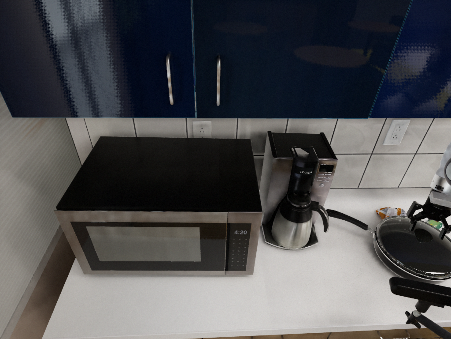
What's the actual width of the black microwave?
56.9 cm.
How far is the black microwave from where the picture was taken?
83.4 cm.
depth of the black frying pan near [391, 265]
101.1 cm.
